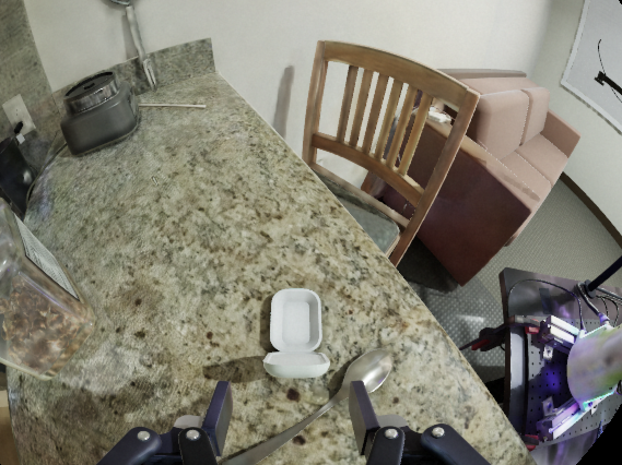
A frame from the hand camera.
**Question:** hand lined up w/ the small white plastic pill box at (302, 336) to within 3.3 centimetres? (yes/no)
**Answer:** yes

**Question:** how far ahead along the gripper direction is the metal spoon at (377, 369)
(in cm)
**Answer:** approximately 6.4 centimetres

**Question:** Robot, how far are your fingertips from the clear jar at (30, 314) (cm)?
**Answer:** approximately 21.4 centimetres

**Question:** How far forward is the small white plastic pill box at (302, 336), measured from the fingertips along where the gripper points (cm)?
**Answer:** approximately 9.7 centimetres

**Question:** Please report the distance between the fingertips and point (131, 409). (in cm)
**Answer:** approximately 17.1 centimetres

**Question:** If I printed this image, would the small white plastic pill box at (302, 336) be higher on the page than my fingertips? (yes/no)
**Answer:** yes

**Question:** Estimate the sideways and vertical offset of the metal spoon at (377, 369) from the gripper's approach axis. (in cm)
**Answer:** right by 7.2 centimetres, then down by 3.6 centimetres

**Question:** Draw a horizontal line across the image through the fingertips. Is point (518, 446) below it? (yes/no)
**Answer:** yes

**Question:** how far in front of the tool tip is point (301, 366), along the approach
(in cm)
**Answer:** approximately 2.4 centimetres

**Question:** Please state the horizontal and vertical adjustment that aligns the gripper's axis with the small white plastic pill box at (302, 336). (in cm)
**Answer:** right by 1.1 centimetres, then down by 1.7 centimetres

